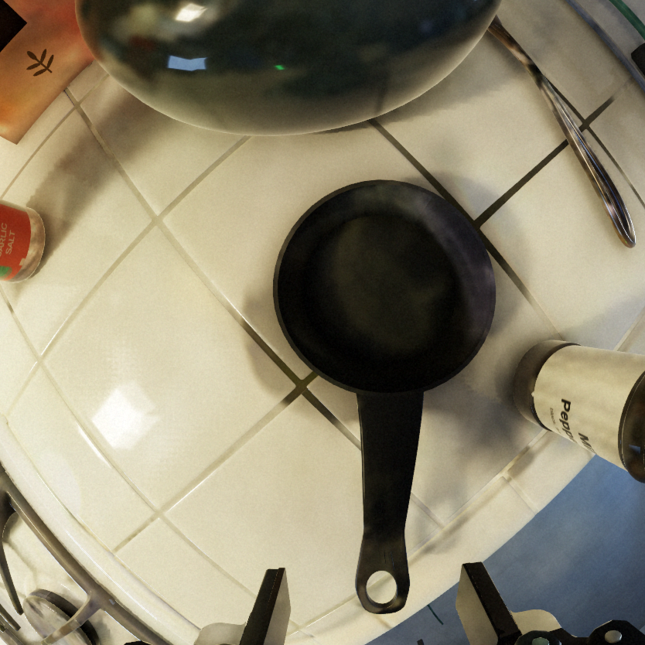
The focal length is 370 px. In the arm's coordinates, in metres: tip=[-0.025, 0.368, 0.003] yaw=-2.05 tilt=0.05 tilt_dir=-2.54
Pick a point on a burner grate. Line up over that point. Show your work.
Burner grate: at (5, 494)
Spot straight below the gripper: (368, 543)
Offset right in the image ≈ -0.249 m
Offset up in the image ≈ -0.036 m (measured parallel to the ground, though from here the point appears above the landing spot)
Image right, in the arm's axes = (cos(yaw), sin(yaw)) = (cos(-2.05), sin(-2.05)) = (-0.461, -0.887)
Image up, in the arm's axes = (-sin(yaw), cos(yaw)) = (0.887, -0.461)
Move = offset right × image right + offset up × image up = -0.249 × (-0.461, -0.887) + (-0.036) × (0.887, -0.461) = (0.083, 0.237) m
New position = tip + move = (-0.025, 0.368) + (0.083, 0.237) = (0.058, 0.605) m
Length of the move = √(0.083² + 0.237²) = 0.251 m
Lined up before the move (within 0.02 m)? 0.251 ≥ 0.02, so no
